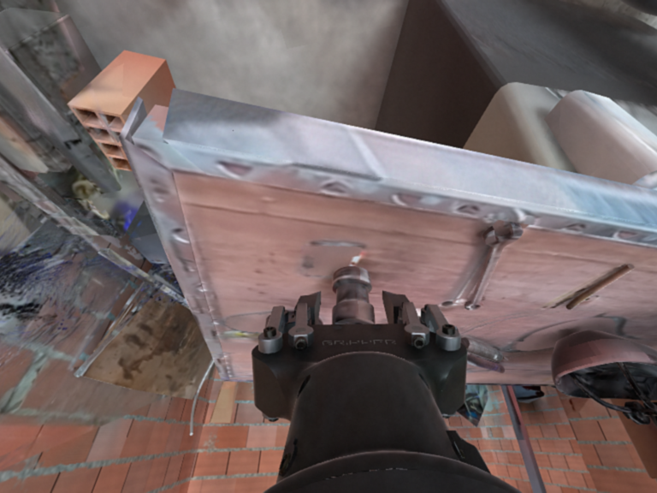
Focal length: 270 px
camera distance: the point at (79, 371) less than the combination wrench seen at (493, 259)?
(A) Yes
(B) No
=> B
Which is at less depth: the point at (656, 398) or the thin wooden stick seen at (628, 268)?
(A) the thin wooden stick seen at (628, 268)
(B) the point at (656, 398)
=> A
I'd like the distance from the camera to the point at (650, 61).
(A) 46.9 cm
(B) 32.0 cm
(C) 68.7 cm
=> A
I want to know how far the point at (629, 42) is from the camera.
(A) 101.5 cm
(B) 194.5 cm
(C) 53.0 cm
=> C
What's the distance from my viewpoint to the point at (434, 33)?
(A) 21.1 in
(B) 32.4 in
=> A
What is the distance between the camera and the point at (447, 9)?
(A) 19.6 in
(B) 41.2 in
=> A
